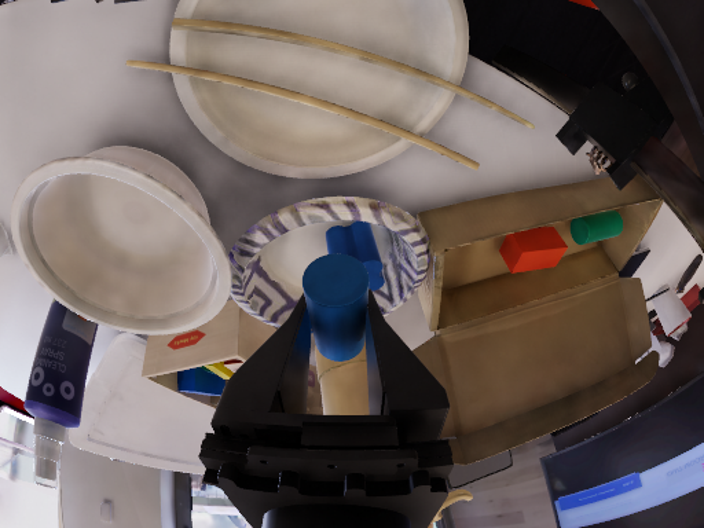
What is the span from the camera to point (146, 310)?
0.688ft

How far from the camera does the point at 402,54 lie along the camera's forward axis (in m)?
0.146

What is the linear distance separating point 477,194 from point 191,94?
0.211m

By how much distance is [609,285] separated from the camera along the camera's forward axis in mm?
296

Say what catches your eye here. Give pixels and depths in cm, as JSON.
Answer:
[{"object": "blue block", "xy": [332, 290], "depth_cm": 13.4}, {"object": "white bowl", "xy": [109, 244], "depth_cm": 20.2}, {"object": "purple spray bottle", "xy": [48, 403], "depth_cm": 13.6}, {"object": "wooden chopstick", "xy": [211, 26], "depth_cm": 10.4}]

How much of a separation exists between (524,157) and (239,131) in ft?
0.663

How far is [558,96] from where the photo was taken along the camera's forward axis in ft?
0.429

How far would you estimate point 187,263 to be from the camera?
0.223 metres

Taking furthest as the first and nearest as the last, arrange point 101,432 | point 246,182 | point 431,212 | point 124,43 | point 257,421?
point 101,432, point 431,212, point 246,182, point 124,43, point 257,421

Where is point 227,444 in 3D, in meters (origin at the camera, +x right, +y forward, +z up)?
(-0.040, 0.086, -0.058)

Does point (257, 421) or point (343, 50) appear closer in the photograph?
point (257, 421)

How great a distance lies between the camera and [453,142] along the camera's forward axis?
0.197m

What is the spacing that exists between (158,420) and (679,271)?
1105 millimetres

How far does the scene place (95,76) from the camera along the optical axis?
0.386 ft

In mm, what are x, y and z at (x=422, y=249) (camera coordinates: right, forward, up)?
(49, 217, 10)

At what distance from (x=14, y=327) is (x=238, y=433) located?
19.08 inches

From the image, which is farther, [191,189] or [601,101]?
[191,189]

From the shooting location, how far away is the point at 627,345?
28.0 centimetres
